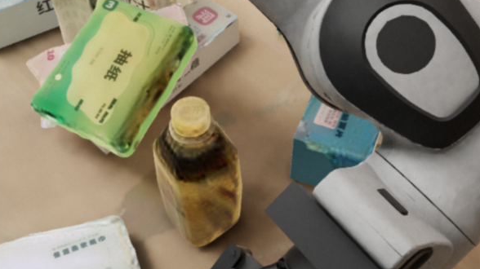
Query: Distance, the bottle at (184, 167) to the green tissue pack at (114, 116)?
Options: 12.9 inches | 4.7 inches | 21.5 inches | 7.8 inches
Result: 4.7 inches
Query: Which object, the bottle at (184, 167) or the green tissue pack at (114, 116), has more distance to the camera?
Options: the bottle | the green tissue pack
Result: the green tissue pack
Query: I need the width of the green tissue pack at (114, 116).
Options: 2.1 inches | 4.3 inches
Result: 4.3 inches
